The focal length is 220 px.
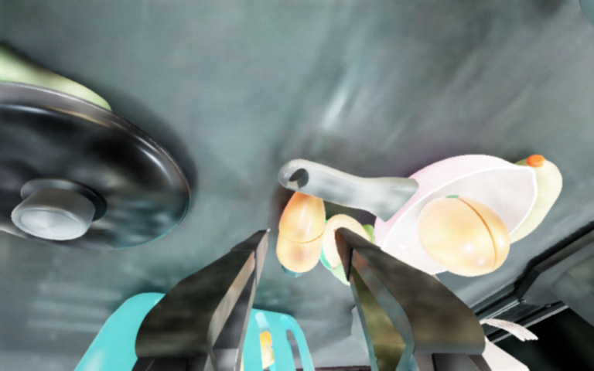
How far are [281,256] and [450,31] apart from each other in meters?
0.166

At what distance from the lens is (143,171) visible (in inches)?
4.47

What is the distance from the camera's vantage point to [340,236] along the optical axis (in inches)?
4.94

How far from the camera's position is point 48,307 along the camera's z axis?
0.630ft

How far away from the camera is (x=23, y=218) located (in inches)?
3.94

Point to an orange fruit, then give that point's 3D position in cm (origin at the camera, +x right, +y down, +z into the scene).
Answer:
(449, 218), at (10.3, 2.2, 15.0)

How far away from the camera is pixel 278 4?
0.317ft

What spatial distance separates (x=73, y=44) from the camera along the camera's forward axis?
0.306 feet

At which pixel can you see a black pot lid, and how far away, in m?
[97,182], 0.111 m

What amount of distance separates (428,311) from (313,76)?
0.365ft

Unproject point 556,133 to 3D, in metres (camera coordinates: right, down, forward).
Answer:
(0.197, -0.040, 0.168)

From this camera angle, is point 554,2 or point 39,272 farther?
point 39,272

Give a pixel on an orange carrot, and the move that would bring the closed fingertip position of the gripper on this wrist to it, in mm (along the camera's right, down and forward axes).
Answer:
[309,232], offset (5, 0, 4)

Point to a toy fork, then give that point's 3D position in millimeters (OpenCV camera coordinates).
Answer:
(517, 330), at (170, 111, 170)

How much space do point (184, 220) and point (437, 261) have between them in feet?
0.610

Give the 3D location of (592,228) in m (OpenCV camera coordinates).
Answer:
(0.365, 0.053, 0.274)

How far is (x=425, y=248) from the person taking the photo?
0.548 feet

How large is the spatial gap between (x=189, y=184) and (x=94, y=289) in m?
0.143

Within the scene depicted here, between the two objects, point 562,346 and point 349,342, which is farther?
point 562,346

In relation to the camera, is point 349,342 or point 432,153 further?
point 349,342

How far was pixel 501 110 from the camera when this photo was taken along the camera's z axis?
14.8 cm
